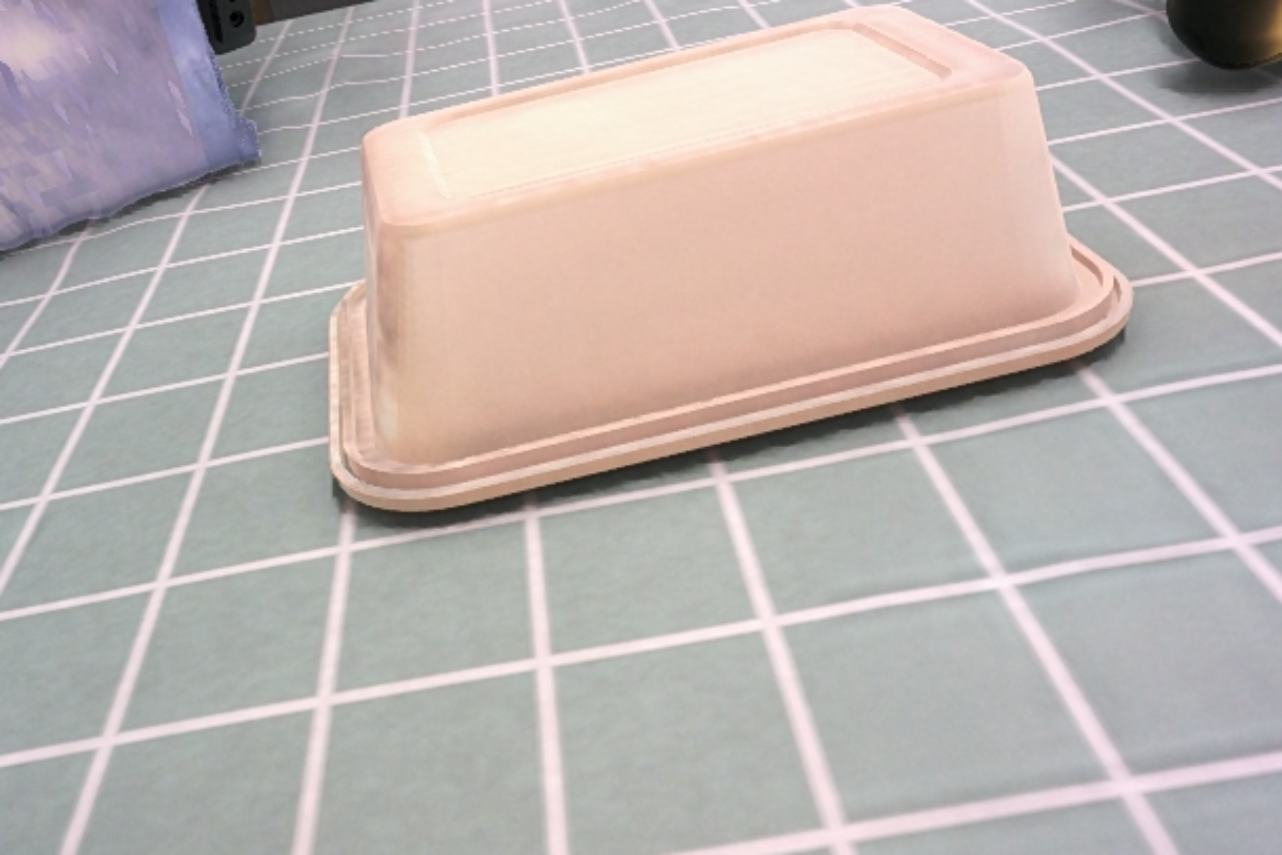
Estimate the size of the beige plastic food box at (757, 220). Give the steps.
Physical size ≈ 17.6 cm
Edges: (341, 321), (1048, 151)
Size in the image = √((1048 - 341)² + (321 - 151)²) = 727 px
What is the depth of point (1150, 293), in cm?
29.2
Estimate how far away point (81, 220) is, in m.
0.484
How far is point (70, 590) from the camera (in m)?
0.272
